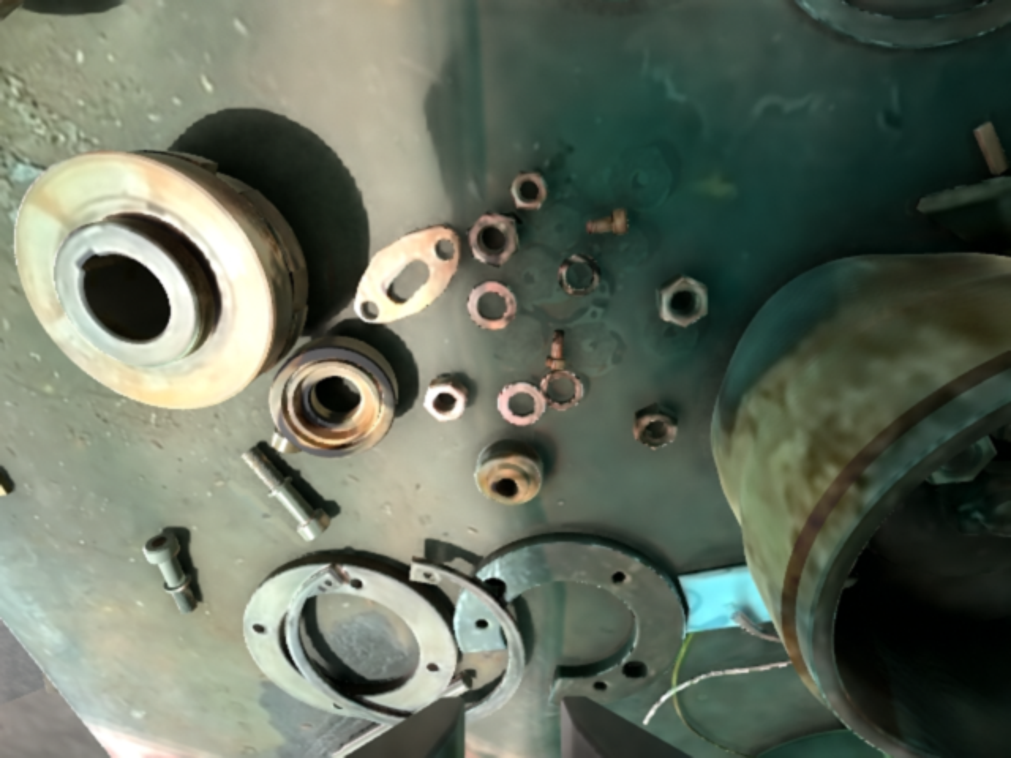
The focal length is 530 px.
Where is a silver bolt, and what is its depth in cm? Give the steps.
Pixel: (310, 528)
Opposite edges: (243, 454), (322, 532)
Apparent span = sqrt((322 - 243)^2 + (532 - 454)^2) = 111 px
Real span: about 3.6 cm
Distance from the camera = focal length * real span / apparent span = 530 * 3.6 / 111 = 17.2 cm
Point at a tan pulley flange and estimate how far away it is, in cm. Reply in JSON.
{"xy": [138, 250], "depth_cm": 10.7}
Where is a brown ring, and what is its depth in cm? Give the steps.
Pixel: (318, 422)
Opposite edges: (270, 397), (397, 397)
Apparent span = 397 - 270 = 127 px
Real span: about 3.4 cm
Distance from the camera = focal length * real span / apparent span = 530 * 3.4 / 127 = 14.2 cm
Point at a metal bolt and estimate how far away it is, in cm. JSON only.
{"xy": [166, 556], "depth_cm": 18.2}
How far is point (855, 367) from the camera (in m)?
0.090
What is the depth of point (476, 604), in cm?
18.4
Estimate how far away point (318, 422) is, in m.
0.151
